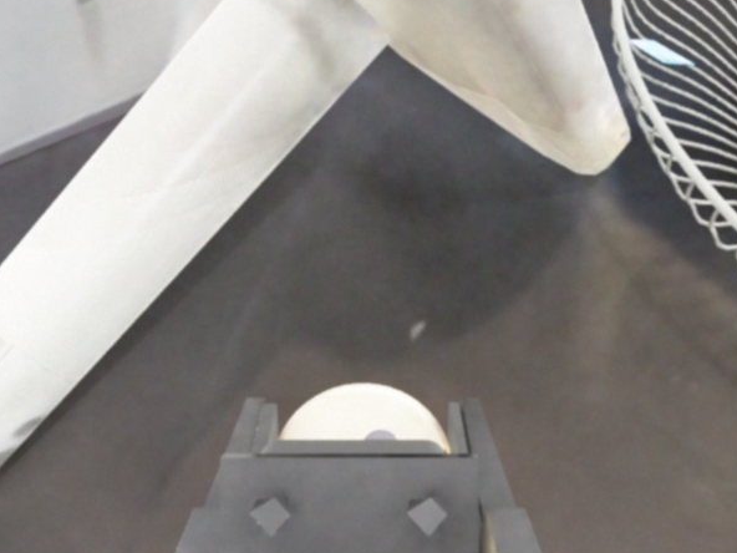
How far from the camera would you say the point at [487, 376] is? No need to be exact.
Answer: Judging by eye, the point at [487, 376] is 13 in from the camera.
In this picture, how far from the camera is the point at [98, 335]? No need to be exact.
Answer: Along the camera's viewing axis, the point at [98, 335] is 12 in out.
Distance, the point at [702, 79] to the point at [242, 534]? No need to be exact.
Answer: In the real scene, the point at [702, 79] and the point at [242, 534] are separated by 17 in, point to point.
What's the depth of the point at [242, 534] in this frame? No need to be exact.
Answer: The point at [242, 534] is at a depth of 3 in.
